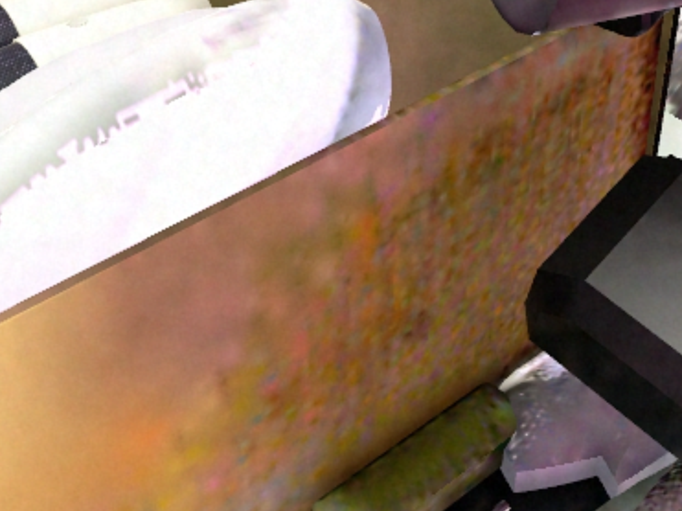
Operator: Estimate how far the point at x=263, y=142 lies from the point at x=309, y=317 in the physical scene.
Robot: roughly 89mm
Operator: Estimate how far the point at x=567, y=412 lies from the point at x=589, y=171 in the physical scene.
Robot: roughly 64mm
Operator: Estimate how far the point at x=640, y=390 lies from the point at x=381, y=296 in the physical scene.
Robot: roughly 70mm
Operator: Which has the lower depth value, the point at x=309, y=317 or the point at x=263, y=142?
Robot: the point at x=309, y=317
